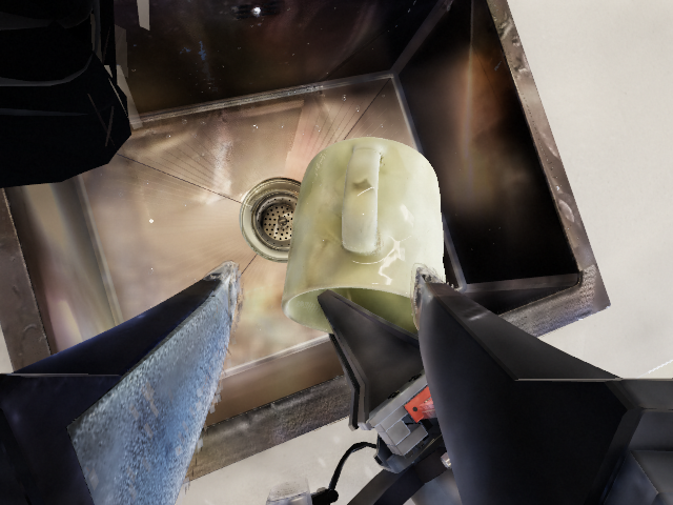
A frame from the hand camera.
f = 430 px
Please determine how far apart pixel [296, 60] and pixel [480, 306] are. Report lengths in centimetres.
50.0
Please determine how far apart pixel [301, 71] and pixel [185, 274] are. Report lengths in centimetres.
29.6
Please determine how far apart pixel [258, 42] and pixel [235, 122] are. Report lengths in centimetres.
13.1
